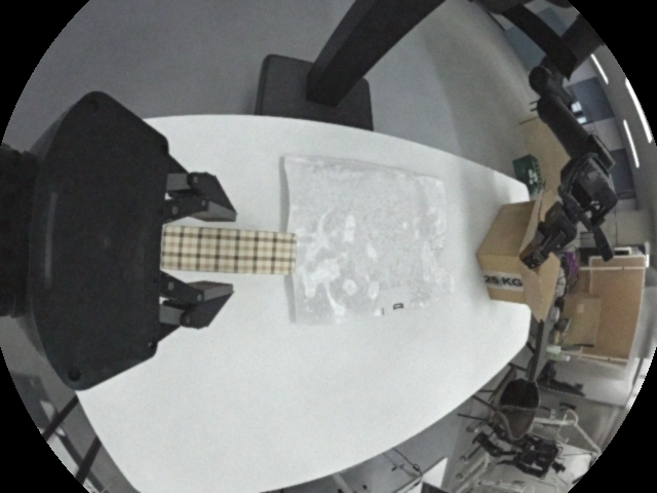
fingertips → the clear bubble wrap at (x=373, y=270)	8.0in.
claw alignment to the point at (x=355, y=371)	Right 4.1in, then down 6.7in.
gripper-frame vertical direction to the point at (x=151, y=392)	Down.
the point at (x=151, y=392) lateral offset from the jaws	Left 5.8in.
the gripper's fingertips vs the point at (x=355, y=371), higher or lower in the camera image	Higher.
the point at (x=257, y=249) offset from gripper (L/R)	Right 1.1in.
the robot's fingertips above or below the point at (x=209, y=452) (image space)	Above.
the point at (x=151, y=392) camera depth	7.8in.
